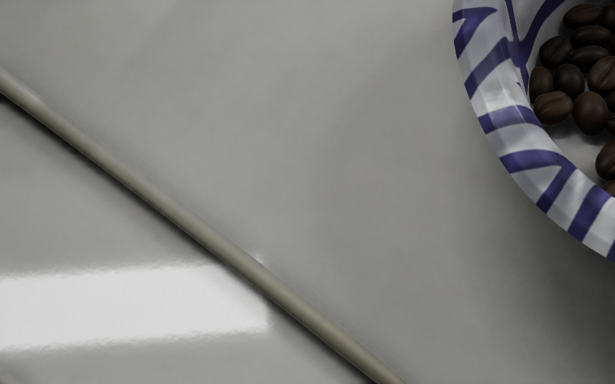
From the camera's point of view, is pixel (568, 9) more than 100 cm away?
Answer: No
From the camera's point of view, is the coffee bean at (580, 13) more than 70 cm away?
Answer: No
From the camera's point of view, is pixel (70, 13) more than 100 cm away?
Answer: No
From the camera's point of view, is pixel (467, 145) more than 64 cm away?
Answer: No
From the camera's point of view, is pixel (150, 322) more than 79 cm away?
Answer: No
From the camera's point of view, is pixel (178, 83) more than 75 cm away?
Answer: No
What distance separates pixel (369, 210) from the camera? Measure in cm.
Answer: ~48.7 cm
